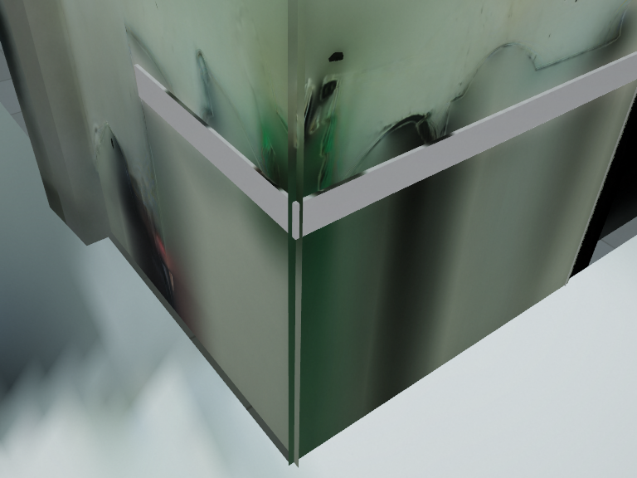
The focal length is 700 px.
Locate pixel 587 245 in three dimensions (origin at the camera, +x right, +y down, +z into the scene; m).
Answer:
(0.843, 0.019, 2.194)

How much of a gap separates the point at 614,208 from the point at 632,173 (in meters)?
0.133

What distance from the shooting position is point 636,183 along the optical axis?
2331 millimetres

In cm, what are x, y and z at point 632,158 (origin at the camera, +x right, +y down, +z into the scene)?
(98.2, -25.0, 219.2)

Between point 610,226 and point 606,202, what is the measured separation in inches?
13.35

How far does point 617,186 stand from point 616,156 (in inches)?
6.10

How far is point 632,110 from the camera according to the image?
1856 mm

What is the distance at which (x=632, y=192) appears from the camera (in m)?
2.349

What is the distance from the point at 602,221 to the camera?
7.101ft

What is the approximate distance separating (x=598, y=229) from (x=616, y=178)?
0.659ft

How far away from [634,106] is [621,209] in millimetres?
612

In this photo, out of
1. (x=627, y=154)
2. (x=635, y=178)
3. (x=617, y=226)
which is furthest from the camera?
(x=617, y=226)

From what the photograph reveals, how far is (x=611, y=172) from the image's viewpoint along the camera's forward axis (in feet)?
6.546

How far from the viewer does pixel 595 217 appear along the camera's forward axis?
6.902 feet

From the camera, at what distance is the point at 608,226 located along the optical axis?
2.384m

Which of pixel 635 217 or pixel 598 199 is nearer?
pixel 598 199

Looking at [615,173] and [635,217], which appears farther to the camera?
[635,217]

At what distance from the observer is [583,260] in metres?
2.244

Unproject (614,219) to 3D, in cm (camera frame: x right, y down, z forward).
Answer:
(100.6, -6.6, 238.4)

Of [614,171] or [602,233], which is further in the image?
[602,233]

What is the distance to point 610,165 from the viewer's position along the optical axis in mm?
1966

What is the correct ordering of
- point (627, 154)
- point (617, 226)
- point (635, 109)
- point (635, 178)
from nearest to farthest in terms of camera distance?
point (635, 109) → point (627, 154) → point (635, 178) → point (617, 226)

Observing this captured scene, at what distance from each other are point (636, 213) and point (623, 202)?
0.178 metres
